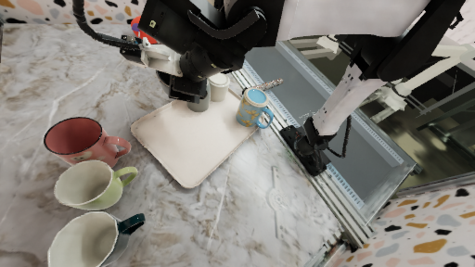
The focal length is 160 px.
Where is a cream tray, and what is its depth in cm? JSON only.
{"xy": [197, 133], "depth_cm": 51.9}
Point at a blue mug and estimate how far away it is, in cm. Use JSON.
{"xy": [259, 99], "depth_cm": 51.8}
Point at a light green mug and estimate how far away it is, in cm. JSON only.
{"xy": [80, 192], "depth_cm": 33.4}
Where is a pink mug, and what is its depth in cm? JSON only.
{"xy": [79, 132], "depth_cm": 36.4}
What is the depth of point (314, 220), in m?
0.47
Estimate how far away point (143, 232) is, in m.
0.36
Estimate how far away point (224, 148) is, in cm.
51.5
